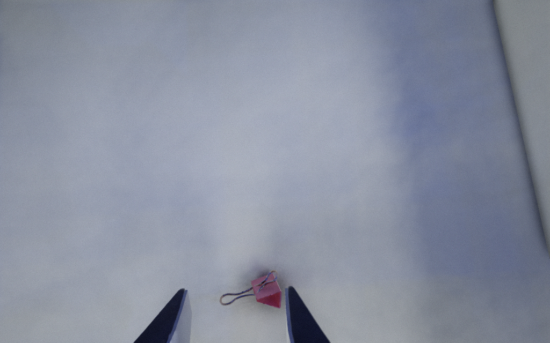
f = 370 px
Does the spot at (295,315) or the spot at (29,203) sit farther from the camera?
spot at (29,203)

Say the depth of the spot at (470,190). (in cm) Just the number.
16.8

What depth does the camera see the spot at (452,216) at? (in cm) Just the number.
16.5

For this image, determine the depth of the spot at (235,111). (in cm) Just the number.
17.5

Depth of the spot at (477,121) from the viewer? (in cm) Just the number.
17.4

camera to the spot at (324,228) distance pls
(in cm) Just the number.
16.4

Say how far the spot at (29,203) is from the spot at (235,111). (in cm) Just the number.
10.1

